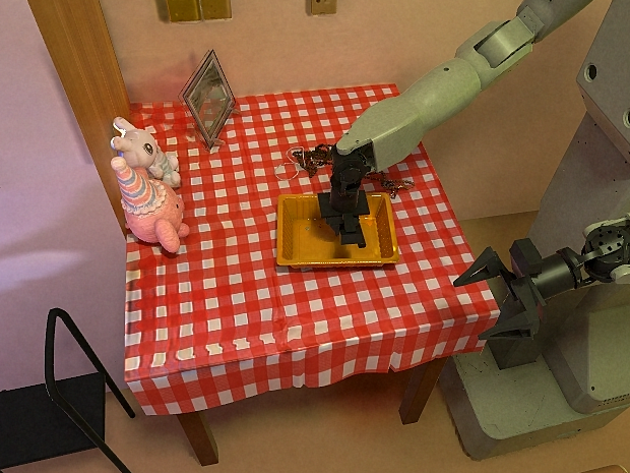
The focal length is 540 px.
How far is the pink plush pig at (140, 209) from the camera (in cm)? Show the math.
True span ≈ 13.1 cm
Opposite edges: (127, 228), (162, 181)
Apparent span = √((162 - 127)² + (228 - 181)²) = 59 px
Depth = focal length × true span / apparent span = 540 × 13.1 / 59 = 119.9 cm
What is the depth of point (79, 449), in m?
1.317
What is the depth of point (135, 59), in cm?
141.4
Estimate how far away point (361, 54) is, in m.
1.546
